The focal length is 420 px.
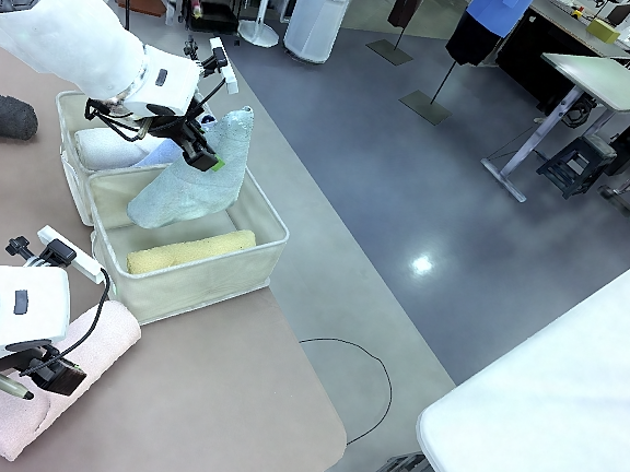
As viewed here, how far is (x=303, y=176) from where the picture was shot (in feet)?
8.23

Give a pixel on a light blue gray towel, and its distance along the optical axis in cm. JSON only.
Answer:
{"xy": [164, 204], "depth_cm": 68.4}

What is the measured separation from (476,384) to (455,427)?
0.12 m

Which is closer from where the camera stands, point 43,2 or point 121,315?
point 43,2

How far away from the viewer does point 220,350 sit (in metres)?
0.71

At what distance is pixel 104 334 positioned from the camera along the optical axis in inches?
23.34

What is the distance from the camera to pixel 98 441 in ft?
1.88

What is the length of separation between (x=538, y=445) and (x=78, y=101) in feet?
3.63

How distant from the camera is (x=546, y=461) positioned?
806 mm

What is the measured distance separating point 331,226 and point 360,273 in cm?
31.9

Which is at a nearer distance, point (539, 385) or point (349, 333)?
point (539, 385)

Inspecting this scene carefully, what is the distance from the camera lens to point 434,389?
6.123ft

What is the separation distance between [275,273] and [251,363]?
1265 mm

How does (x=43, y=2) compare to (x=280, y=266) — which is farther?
(x=280, y=266)

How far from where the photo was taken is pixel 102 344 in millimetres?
587

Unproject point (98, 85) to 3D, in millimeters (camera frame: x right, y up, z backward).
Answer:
(-233, 162, -450)

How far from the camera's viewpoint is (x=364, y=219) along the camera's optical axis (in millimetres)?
2444

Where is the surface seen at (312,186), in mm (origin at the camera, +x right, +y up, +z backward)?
(-18, 291, -2477)
